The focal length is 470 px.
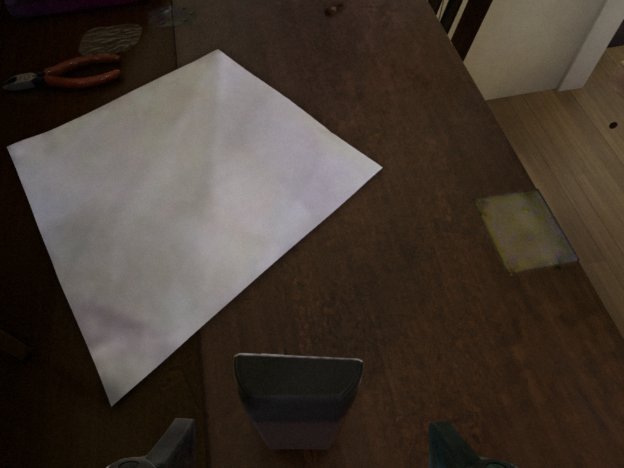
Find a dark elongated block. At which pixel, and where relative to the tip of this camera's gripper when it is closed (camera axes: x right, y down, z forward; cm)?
(279, 396), offset (-1.3, -1.3, 0.4)

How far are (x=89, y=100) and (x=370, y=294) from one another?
375 millimetres

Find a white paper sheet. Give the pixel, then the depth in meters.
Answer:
(138, 209), 0.429 meters

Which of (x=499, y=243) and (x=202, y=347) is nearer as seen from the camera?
(x=202, y=347)

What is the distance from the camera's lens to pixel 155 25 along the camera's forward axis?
22.83 inches

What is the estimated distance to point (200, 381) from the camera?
34.8cm

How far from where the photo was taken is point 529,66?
1528 millimetres

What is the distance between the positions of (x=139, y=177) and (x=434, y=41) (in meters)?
0.39

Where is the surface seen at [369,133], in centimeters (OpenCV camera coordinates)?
(6.0, -10.5, 48.6)

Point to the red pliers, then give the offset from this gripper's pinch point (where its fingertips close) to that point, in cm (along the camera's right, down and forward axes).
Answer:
(42, 78), offset (-29.9, -25.1, 33.3)

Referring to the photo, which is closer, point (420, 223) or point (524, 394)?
point (524, 394)

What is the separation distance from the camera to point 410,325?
0.37 m

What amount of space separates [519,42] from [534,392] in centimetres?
138.1

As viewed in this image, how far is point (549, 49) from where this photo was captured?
1482 millimetres

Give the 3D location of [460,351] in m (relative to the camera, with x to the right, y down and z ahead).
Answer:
(0.116, 0.092, 0.363)

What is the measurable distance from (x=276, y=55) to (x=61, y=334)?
0.38m

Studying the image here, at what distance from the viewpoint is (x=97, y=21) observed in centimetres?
58.8

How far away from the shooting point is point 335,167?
45.9 cm

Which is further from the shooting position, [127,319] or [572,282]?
[572,282]

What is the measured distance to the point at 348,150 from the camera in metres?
0.47
